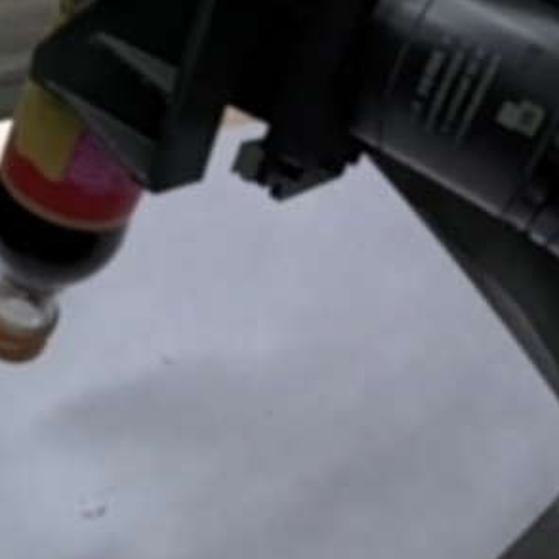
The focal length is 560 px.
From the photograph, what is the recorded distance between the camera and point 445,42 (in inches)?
4.44

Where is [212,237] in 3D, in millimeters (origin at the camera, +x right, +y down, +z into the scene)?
(-59, -37, 494)

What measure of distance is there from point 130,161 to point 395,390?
37.2 centimetres

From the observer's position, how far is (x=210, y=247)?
1.596 ft

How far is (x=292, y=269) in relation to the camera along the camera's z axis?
1.640 feet

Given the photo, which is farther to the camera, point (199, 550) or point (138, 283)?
point (138, 283)

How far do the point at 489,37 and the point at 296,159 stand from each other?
2.08 inches

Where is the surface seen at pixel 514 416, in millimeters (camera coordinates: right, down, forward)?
(219, 125, 480)

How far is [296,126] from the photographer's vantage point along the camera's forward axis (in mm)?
126

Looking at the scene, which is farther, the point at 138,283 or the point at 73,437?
the point at 138,283

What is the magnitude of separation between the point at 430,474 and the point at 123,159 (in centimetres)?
37.7

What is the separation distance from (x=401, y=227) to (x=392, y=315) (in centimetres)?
11.9

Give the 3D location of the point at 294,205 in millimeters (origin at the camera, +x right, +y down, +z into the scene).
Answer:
(15, -73, 550)

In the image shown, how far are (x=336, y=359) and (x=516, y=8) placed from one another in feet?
1.21

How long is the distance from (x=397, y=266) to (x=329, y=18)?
0.45 metres

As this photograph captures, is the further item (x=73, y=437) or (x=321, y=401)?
(x=321, y=401)

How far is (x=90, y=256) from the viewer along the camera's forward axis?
21.5cm

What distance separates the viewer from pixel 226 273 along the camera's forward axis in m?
0.47

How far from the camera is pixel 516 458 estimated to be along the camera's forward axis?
453mm

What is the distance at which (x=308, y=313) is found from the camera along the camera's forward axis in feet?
1.56

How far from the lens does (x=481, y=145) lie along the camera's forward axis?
4.65 inches
